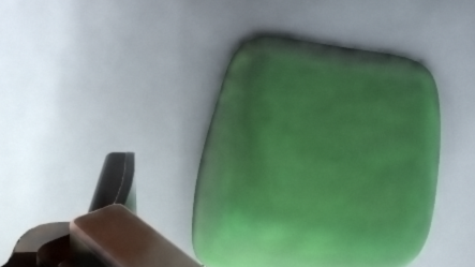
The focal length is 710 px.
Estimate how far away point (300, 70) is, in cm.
25.7
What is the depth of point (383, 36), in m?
0.271
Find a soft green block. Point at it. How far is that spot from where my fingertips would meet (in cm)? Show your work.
Where the fingertips would meet: pixel (314, 168), depth ≈ 17.4 cm
Soft green block: pixel (364, 130), depth ≈ 24.8 cm
Forward = object depth − fingertip depth = 24.8 − 17.4 = 7.4 cm
Right of the fingertips ≈ 2.8 cm
Down from the fingertips ≈ -0.9 cm
Distance = √(forward² + right² + down²) = √(7.4² + 2.8² + (-0.9)²) = 8.0 cm
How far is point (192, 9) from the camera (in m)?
0.266
